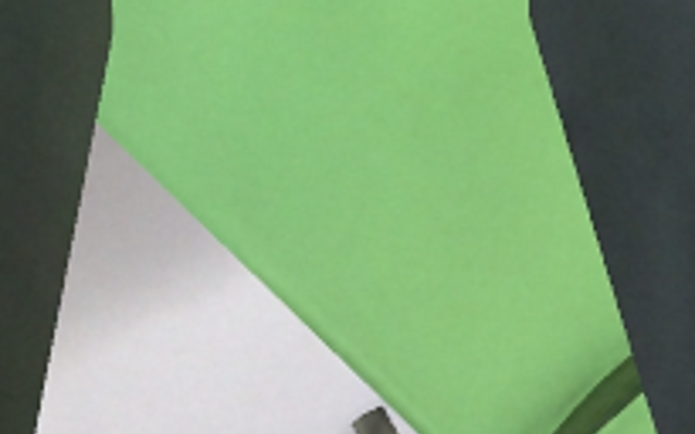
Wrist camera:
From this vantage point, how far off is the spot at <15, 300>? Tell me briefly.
About 72mm.
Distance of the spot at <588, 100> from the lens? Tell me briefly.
The spot at <588, 100> sits about 90mm away.
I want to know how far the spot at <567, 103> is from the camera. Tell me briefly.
That's 97mm.
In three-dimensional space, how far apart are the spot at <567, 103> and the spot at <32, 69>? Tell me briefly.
I'd say 30mm.
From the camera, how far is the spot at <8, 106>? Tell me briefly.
Somewhere near 71mm.
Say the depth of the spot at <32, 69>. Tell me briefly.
I'd estimate 78mm.
